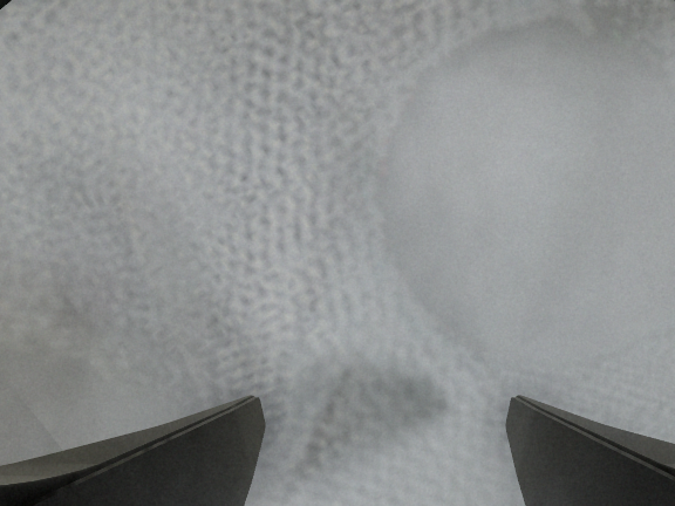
Prompt: What's the fingertip-to-target distance if the target is the spot at (463,244), in cm? Roughly is fine. Answer in a sentence.
Response: From the fingertips, the distance to the spot at (463,244) comes to 5 cm.

Prompt: Check whether the spot at (18,33) sits less than 9.6 cm away from the jaw tips.
Response: No

